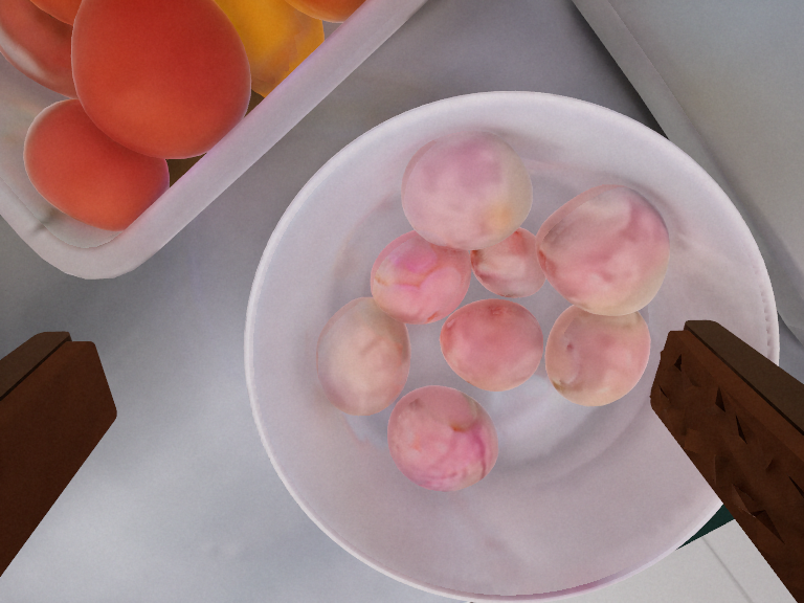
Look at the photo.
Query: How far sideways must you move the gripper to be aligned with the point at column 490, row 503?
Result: Right: 48 mm.
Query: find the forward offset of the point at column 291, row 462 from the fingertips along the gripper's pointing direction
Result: 94 mm.
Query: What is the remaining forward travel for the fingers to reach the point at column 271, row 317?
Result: 121 mm.
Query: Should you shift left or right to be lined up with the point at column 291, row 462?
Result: Left.
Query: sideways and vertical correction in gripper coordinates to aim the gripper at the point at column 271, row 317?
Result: Left: 46 mm, down: 57 mm.
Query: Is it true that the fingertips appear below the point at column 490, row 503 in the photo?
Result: No.
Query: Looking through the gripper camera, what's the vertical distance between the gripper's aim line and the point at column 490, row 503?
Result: Down: 154 mm.
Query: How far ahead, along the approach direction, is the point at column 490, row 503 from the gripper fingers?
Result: 113 mm.
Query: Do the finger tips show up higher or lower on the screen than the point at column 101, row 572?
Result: Higher.
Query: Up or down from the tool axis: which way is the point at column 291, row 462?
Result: Down.
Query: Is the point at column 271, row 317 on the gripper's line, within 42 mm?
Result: No.
